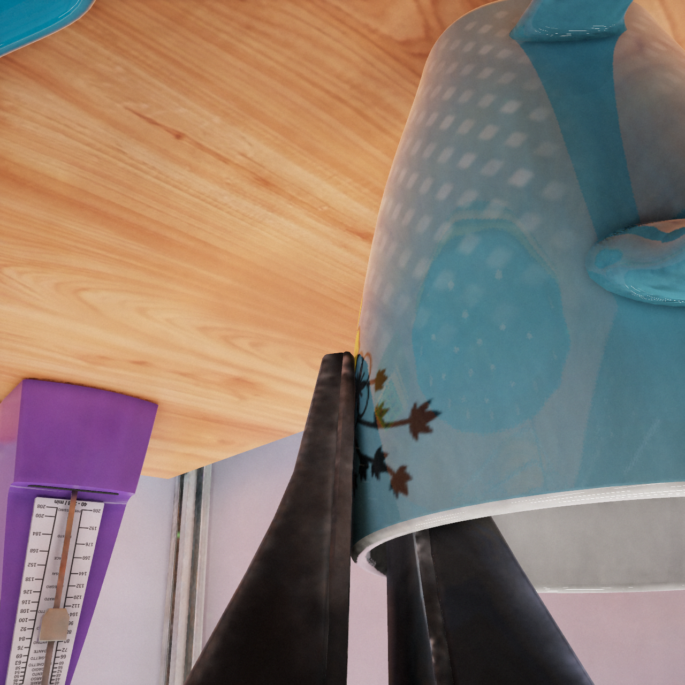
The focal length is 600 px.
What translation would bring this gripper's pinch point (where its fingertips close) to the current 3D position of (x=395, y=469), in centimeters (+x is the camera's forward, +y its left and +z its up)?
(-3.6, -0.2, -0.4)

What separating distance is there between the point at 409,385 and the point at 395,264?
23 mm

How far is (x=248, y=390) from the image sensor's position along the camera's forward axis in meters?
0.435

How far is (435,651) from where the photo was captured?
0.067m

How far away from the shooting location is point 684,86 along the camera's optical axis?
0.092m

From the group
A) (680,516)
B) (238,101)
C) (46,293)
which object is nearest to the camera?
(680,516)

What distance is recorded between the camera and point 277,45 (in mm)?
180

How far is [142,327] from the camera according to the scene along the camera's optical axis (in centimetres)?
33.9

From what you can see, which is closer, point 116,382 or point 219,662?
point 219,662

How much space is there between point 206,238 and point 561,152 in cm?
20.5

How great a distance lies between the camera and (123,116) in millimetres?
202

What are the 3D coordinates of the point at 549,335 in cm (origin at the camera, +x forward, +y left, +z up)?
(6.9, -2.4, 0.1)

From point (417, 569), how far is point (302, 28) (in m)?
0.157

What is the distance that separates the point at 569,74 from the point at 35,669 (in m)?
0.430

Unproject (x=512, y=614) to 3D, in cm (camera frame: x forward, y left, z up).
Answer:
(7.0, -2.0, -3.2)

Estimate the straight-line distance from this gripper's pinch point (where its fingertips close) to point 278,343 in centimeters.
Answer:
25.6

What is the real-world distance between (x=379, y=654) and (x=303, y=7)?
0.457 meters

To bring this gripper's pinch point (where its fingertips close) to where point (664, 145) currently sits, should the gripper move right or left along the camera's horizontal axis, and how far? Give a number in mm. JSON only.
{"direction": "right", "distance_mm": 38}

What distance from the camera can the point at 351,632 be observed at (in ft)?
1.636

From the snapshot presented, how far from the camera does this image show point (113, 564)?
0.614m

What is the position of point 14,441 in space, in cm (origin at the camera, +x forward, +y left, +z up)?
(38.8, 21.1, -6.3)

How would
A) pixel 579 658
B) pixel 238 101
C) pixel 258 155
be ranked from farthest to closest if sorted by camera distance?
pixel 579 658 > pixel 258 155 > pixel 238 101

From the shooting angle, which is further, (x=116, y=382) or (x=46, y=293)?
(x=116, y=382)

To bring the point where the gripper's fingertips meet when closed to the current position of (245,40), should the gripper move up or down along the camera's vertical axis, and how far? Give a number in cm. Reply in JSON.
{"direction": "up", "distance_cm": 10.2}

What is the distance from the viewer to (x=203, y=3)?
0.167 m

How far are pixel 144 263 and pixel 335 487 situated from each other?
22.6cm

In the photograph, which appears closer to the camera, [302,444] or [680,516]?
[302,444]
